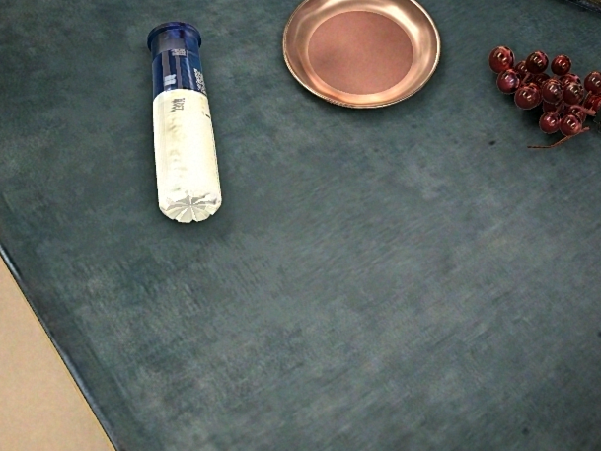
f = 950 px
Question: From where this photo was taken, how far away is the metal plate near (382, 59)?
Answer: The depth is 83.7cm.

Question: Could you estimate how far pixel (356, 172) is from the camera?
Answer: The camera is 78.4cm from pixel (356, 172).

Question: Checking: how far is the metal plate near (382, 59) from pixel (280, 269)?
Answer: About 22.3cm apart.

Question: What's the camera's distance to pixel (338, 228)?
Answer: About 75.9cm.

